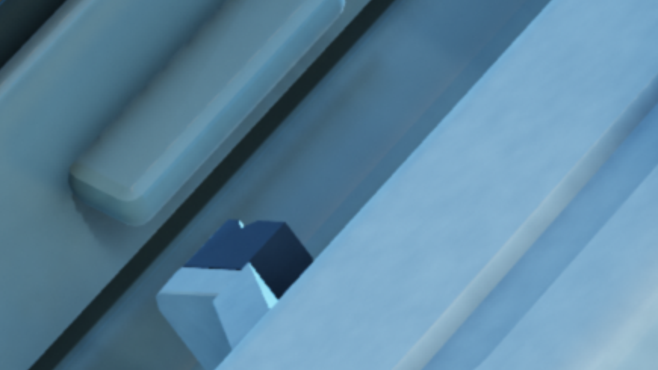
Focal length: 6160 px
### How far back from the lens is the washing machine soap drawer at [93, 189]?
34.4 inches.

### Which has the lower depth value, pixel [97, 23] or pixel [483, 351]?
Pixel [483, 351].

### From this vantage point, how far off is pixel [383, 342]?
29.4 inches.

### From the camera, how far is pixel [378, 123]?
36.8 inches.

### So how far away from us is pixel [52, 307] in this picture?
34.9 inches.

